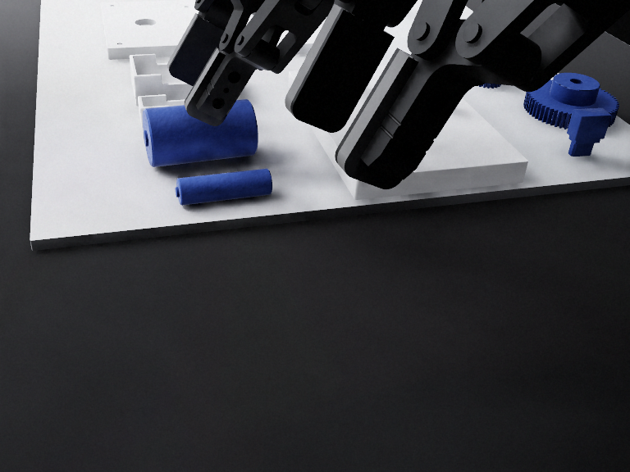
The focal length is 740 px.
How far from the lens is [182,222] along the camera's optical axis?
377 millimetres

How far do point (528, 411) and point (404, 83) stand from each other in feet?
0.507

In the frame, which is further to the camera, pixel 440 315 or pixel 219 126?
pixel 219 126

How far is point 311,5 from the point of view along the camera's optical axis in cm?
34.0

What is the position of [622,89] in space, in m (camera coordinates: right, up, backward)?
(0.237, 0.113, -0.572)

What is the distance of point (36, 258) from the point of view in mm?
355

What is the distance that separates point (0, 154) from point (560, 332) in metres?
0.325

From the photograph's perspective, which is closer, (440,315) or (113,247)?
(440,315)

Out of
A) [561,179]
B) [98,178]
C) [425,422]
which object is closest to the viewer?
[425,422]

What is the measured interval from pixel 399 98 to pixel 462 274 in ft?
0.580

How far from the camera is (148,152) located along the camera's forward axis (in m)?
0.418

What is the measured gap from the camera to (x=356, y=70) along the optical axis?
0.795ft

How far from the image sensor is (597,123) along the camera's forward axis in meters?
0.447

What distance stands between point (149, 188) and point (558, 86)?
0.925 ft

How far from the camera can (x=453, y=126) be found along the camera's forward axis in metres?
0.454

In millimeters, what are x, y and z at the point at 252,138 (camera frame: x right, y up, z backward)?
(-35, 55, -419)

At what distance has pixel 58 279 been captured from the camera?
13.53 inches
